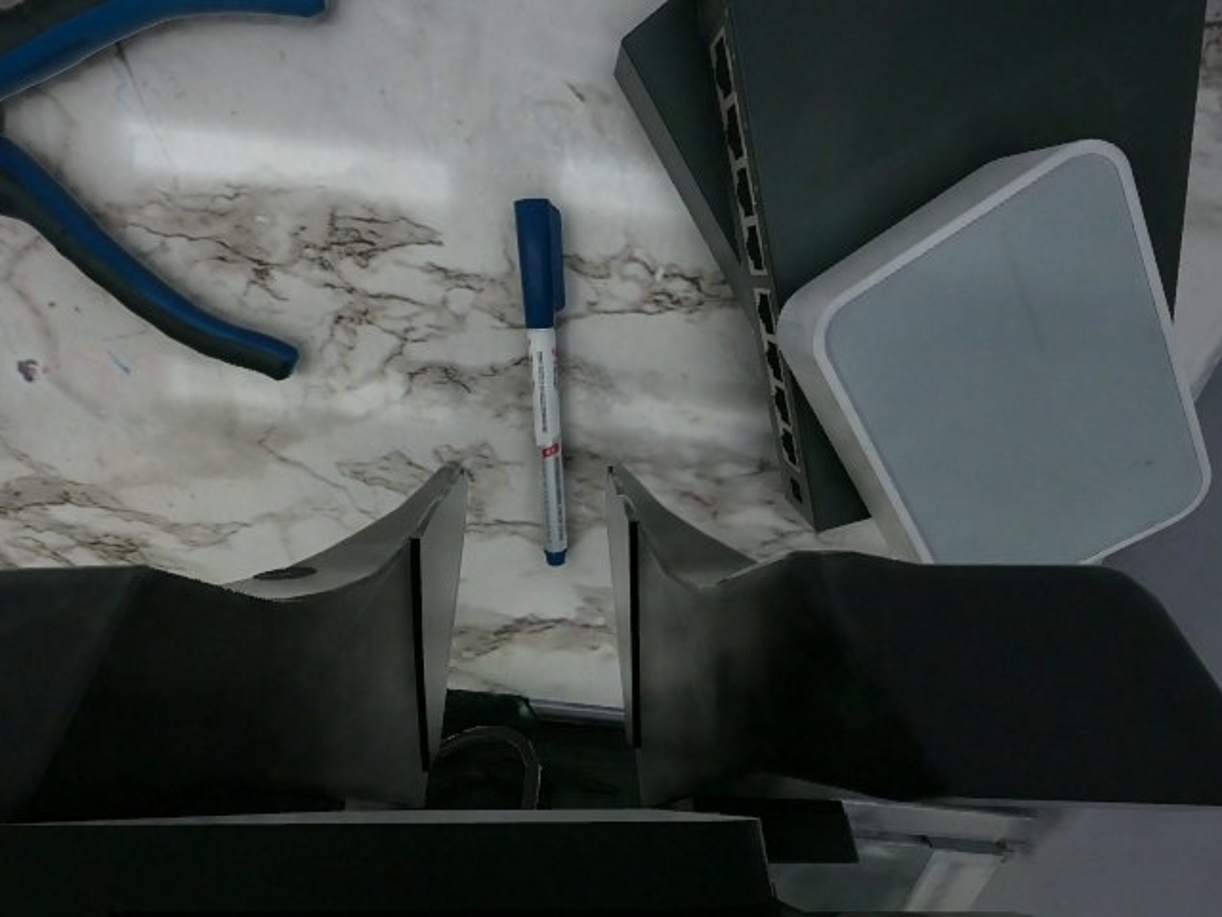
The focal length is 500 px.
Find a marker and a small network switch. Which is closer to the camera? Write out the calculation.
Marker: at (550, 451), depth ≈ 19.5 cm
Small network switch: at (1030, 302), depth ≈ 11.1 cm
Depths: 11.1 < 19.5
Closer to the camera: small network switch
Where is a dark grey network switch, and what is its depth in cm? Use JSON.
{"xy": [671, 83], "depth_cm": 13.8}
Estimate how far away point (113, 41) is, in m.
0.152
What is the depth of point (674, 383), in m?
0.195
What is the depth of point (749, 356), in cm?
19.1
